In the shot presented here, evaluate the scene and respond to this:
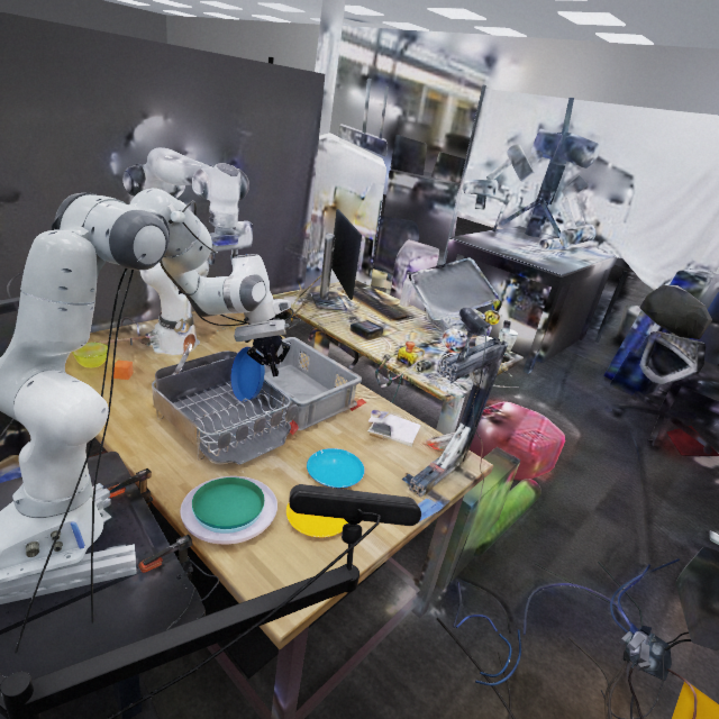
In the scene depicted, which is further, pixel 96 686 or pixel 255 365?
pixel 255 365

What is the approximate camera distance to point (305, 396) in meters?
1.865

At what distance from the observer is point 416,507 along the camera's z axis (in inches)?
25.78

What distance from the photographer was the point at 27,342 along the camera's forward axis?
0.825 metres

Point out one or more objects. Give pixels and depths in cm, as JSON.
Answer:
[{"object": "dish rack", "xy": [243, 426], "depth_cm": 142.9}, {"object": "green plate", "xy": [218, 512], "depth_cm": 129.0}, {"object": "bright blue plate", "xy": [320, 467], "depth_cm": 152.5}, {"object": "white packet", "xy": [398, 429], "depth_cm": 173.6}]

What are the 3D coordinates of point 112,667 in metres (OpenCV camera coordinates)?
(-0.250, 0.313, 0.508)

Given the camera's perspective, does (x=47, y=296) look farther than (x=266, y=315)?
No

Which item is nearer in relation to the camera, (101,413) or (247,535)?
(101,413)

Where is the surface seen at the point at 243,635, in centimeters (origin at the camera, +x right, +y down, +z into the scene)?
(-13.0, 30.8, 55.8)

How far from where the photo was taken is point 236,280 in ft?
4.031

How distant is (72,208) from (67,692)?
74.2 cm

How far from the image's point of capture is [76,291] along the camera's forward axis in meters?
0.830

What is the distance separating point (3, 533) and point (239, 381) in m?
0.872

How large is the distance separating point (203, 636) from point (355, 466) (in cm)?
101.4

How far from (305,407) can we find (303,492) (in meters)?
1.015

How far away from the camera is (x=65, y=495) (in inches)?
37.65

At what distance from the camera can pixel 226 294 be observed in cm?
122.6

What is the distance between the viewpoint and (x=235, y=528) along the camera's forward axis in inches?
48.85
